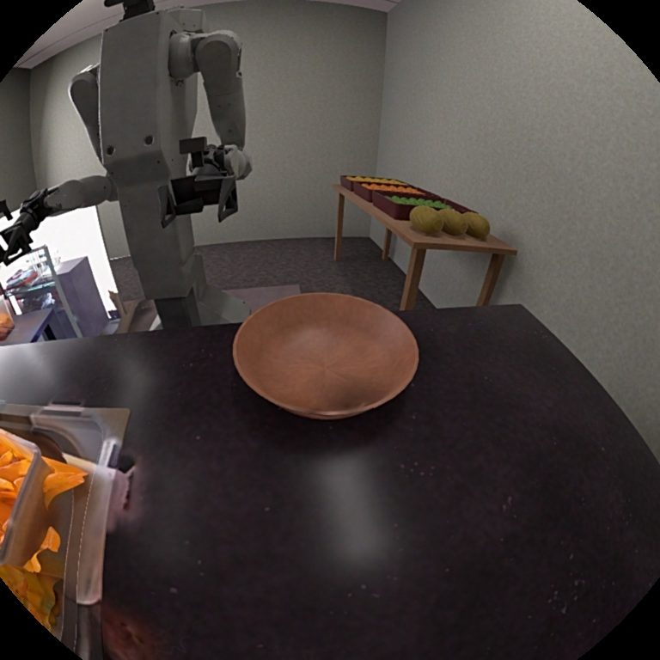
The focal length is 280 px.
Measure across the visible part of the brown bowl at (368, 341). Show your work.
Actual span ≈ 17.9 cm
Edge pixels: (233, 356), (418, 356)
Apparent span = 418 - 233 = 185 px
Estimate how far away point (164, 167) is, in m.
0.574
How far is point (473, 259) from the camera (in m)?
1.582
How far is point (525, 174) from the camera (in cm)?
102.7
